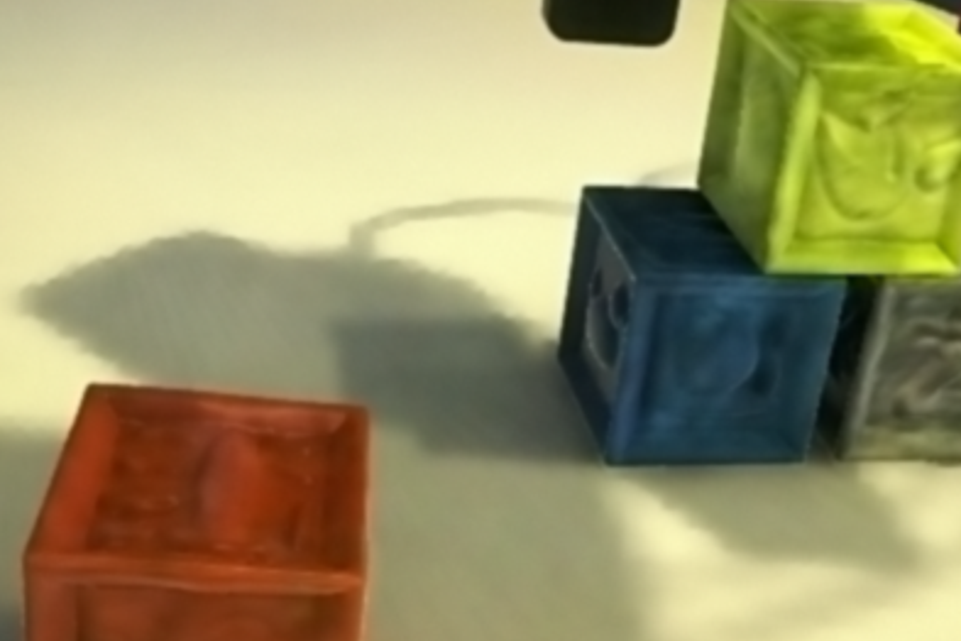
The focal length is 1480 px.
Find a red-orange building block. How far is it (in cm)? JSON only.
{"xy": [213, 634], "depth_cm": 24.0}
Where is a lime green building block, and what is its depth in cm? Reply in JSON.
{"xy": [808, 111], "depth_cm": 33.8}
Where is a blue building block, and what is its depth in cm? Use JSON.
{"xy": [712, 380], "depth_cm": 36.5}
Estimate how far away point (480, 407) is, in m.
0.389
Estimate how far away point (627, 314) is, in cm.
36.5
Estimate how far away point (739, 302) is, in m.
0.360
